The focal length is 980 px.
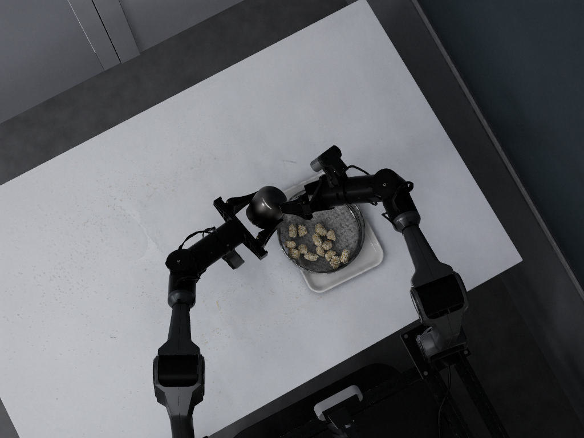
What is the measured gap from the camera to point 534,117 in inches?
85.68

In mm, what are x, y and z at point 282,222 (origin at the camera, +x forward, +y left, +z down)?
(2112, 22, 8)

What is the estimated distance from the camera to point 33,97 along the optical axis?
3077mm

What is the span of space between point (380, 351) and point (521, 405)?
1.502ft

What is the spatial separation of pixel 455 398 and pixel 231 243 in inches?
47.62

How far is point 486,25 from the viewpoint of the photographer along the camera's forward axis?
2.186 meters

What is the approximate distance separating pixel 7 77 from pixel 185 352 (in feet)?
4.426

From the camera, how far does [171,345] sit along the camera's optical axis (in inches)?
74.08

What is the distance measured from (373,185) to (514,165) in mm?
639

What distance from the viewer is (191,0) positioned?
9.902ft

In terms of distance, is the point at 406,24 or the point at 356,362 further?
the point at 356,362

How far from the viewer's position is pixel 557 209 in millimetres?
2307

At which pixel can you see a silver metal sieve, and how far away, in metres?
[357,217], 2.300 metres

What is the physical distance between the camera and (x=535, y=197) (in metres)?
2.413

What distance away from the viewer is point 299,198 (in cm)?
198.3

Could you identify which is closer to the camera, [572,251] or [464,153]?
[572,251]

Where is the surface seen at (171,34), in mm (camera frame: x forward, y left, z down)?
(3174, 391, -599)

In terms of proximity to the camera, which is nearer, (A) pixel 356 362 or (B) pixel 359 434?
(B) pixel 359 434
